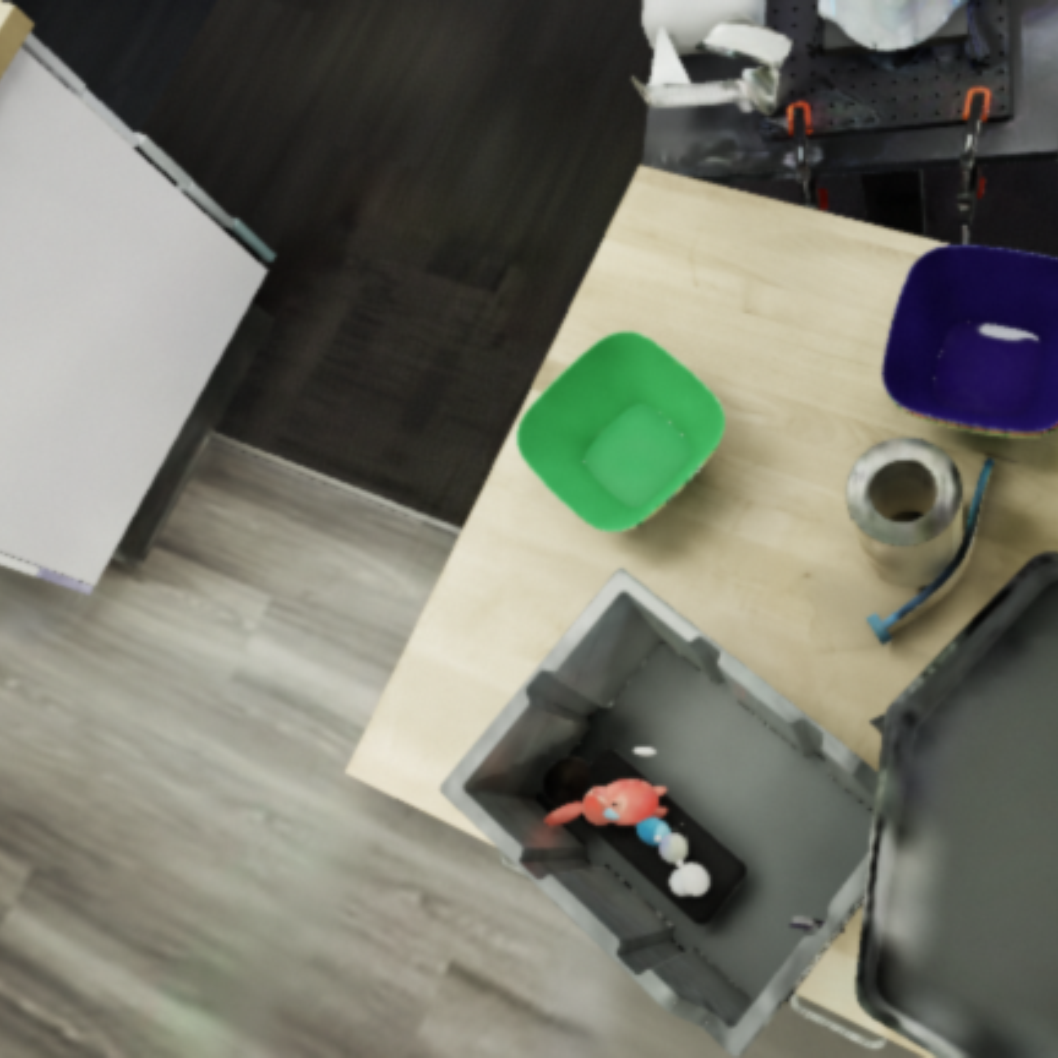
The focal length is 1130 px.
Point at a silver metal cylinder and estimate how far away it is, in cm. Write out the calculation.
Position in the image: (914, 554)
Edge pixels: (849, 513), (961, 513)
Size in the image = 961 - 849 = 112 px
Actual size ≈ 10.2 cm
Depth = focal length × actual size / size in the image = 1130 × 10.2 / 112 = 102.9 cm
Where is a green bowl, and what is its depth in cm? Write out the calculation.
Position in the image: (640, 437)
Edge pixels: (556, 496), (685, 367)
Size in the image = √((685 - 556)² + (496 - 367)²) = 182 px
Actual size ≈ 19.9 cm
Depth = focal length × actual size / size in the image = 1130 × 19.9 / 182 = 123.6 cm
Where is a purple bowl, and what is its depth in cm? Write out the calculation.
Position in the image: (966, 356)
Edge pixels: (972, 428), (1008, 250)
Size in the image = √((1008 - 972)² + (428 - 250)²) = 182 px
Actual size ≈ 18.8 cm
Depth = focal length × actual size / size in the image = 1130 × 18.8 / 182 = 116.7 cm
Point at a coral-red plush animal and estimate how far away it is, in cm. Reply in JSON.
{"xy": [623, 799], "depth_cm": 109.8}
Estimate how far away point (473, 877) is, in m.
2.091
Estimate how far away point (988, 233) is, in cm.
225.9
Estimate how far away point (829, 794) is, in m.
1.127
